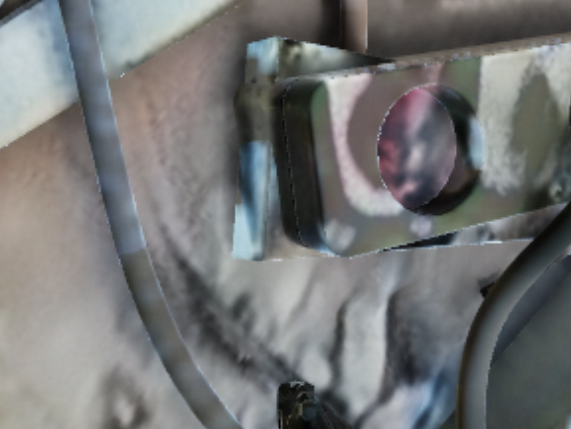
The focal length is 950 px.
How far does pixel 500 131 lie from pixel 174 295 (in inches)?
4.33

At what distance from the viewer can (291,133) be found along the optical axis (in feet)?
0.870

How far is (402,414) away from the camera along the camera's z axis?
32.9 centimetres

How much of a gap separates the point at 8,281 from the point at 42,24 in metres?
0.071

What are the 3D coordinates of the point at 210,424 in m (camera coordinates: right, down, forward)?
(-0.022, 0.059, 0.274)

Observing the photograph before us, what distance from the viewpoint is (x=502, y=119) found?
0.957 feet

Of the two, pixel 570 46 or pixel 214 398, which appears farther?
pixel 570 46

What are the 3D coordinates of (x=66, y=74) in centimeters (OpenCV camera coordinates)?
(-6.0, -3.8, 25.2)

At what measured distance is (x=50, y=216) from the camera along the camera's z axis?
26.3 cm

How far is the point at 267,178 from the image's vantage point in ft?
0.904

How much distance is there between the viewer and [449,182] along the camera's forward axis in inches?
11.66

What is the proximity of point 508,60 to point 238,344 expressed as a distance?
12.0 cm

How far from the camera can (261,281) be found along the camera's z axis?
0.990 feet

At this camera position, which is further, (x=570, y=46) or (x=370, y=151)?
(x=570, y=46)

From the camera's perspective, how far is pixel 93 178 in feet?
0.882

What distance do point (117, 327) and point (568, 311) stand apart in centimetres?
16.7
